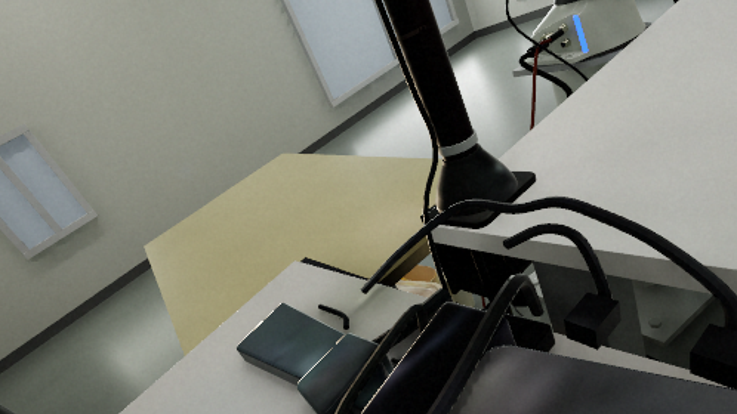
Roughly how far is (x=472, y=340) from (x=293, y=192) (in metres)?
0.666

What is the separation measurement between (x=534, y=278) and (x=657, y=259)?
1.176 metres

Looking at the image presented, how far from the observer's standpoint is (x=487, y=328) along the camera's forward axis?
0.636 feet

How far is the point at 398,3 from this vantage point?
0.305 meters

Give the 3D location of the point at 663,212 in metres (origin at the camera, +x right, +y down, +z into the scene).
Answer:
(0.168, 0.006, 0.279)

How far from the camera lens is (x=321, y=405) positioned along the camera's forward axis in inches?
9.81

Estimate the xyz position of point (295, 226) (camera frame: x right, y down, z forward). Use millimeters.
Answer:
(-124, 34, 664)

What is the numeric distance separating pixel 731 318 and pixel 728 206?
0.380 ft

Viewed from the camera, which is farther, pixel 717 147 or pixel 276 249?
pixel 276 249

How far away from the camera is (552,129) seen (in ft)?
1.449

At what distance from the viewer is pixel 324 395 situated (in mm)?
256

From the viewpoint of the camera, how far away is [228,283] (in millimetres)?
582

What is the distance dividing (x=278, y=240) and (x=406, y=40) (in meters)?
0.404

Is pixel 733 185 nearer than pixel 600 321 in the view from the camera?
No

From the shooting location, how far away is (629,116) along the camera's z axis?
403 millimetres

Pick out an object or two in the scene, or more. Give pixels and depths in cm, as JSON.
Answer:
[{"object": "dark teal block", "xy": [329, 374], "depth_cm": 27.1}]

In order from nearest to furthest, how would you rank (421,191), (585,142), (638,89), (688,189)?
(688,189), (585,142), (638,89), (421,191)

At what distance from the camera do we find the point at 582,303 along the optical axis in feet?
0.676
